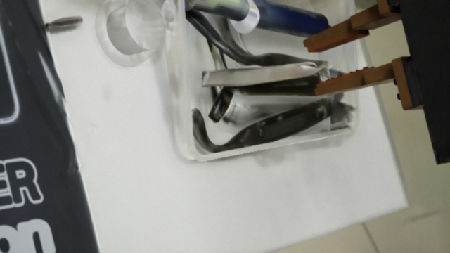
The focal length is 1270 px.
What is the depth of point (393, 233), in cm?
236.8
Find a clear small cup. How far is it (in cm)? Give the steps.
Location: (131, 35)
Opposite edges: (95, 33), (165, 33)
Apparent span = 165 − 95 = 70 px
Real span ≈ 3.7 cm
Depth = focal length × real span ÷ apparent span = 1270 × 3.7 ÷ 70 = 67.1 cm
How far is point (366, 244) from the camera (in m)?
2.292
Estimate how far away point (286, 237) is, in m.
0.721
